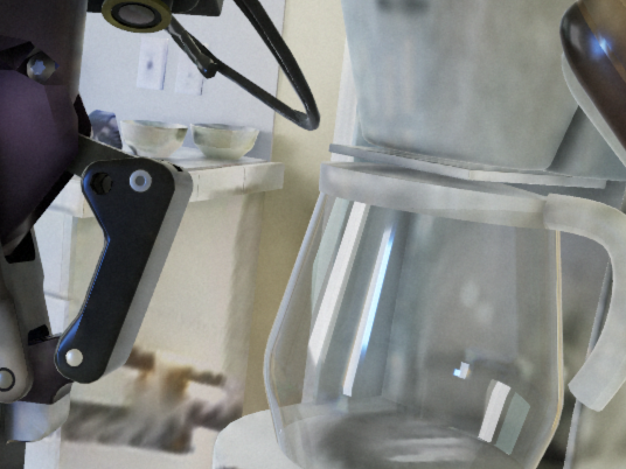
- depth of the point at x=597, y=75: 8.8 in
- camera depth of the point at x=123, y=289: 10.1 in
- the coffee jug located at x=456, y=280-the bowl located at x=133, y=134 closer to camera: the coffee jug
- depth reading for the point at x=123, y=196: 10.1 in
